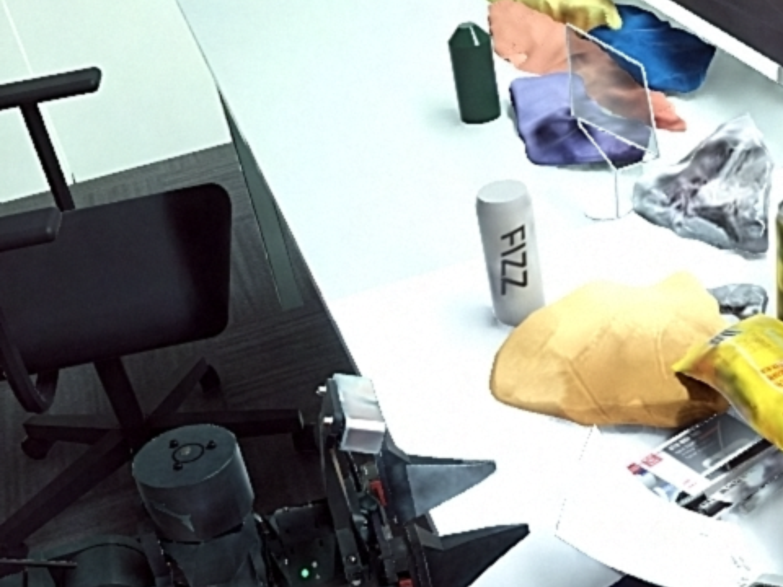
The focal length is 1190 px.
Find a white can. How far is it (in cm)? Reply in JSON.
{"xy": [522, 278], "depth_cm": 121.6}
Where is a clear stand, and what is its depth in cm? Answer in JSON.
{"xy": [609, 90], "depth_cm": 130.5}
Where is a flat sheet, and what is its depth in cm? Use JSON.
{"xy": [716, 560], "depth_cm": 90.6}
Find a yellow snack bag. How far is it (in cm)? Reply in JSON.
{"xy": [780, 393], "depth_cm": 95.7}
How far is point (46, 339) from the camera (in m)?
1.90
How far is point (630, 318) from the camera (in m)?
1.14
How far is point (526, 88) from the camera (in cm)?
167.6
